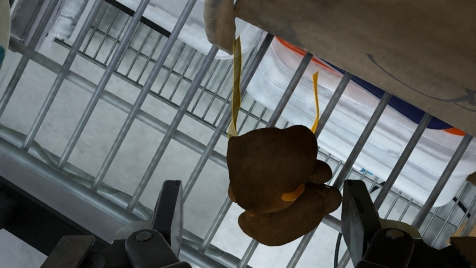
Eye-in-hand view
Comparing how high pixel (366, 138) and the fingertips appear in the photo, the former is higher.
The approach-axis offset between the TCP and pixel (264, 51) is 5.4cm.
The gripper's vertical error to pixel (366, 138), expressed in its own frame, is 1.0cm up.
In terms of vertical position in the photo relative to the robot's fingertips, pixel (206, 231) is further down.
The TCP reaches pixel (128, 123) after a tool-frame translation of 6.2cm left, 1.2cm up and 4.9cm forward.
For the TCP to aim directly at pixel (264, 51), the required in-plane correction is 0.2cm right and 4.5cm up.
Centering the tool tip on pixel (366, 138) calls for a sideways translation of 4.8cm right.
